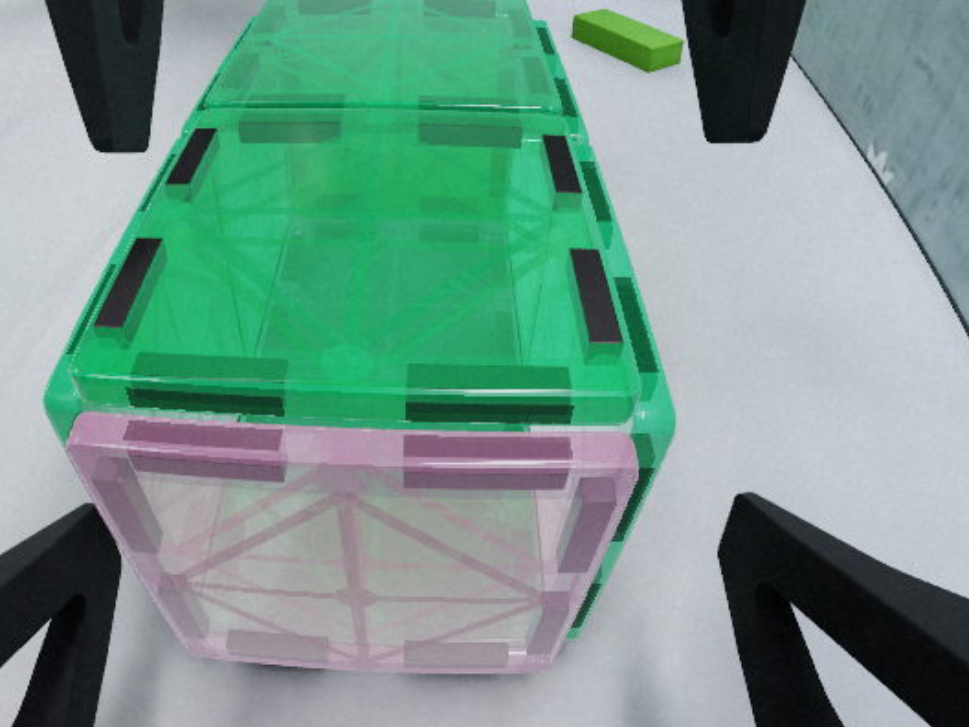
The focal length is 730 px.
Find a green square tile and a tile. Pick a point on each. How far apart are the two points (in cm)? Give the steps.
Green square tile: at (336, 307), depth: about 9.7 cm
Tile: at (474, 63), depth: about 15.9 cm
Gap in the image plane: about 5.7 cm
Depth gap = 15.9 - 9.7 = 6.2 cm
Distance = sqrt(gap in the image plane^2 + depth gap^2) = sqrt(5.7^2 + 6.2^2) = 8.4 cm
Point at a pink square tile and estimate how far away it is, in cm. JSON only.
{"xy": [333, 548], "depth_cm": 9.8}
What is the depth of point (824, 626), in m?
0.08
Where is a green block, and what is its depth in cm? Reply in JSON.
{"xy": [632, 33], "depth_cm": 37.7}
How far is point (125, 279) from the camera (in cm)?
10.1
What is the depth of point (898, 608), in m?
0.06
